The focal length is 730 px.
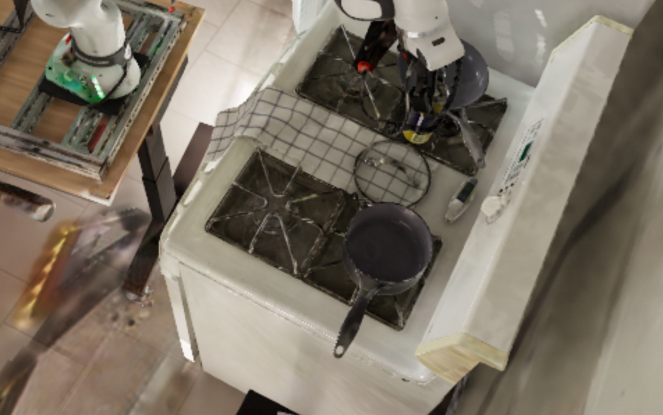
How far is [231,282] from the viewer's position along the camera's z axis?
1417 millimetres

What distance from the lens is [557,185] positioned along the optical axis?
127.7 cm

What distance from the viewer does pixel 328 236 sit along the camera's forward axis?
148.8cm

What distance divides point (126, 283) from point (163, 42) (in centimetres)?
78.1

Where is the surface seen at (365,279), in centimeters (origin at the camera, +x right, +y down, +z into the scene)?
(6.2, 13.2, 134.8)

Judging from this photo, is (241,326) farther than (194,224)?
Yes

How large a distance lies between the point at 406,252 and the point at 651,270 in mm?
469

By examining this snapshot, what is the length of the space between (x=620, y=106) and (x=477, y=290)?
96.7 centimetres

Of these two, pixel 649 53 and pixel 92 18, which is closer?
pixel 92 18

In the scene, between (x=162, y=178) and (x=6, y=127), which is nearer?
(x=6, y=127)

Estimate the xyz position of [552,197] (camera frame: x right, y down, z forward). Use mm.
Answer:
(379, -18, 1266)

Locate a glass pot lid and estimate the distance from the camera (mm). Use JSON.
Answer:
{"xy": [392, 162], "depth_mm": 1522}

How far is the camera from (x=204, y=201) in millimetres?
1480

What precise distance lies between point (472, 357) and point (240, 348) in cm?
79.1

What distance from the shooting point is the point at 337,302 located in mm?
1429

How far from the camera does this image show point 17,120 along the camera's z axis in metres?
1.691

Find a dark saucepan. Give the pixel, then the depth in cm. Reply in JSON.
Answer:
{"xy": [379, 259], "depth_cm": 143.5}

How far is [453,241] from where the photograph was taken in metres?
1.515

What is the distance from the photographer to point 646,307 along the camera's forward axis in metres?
1.069
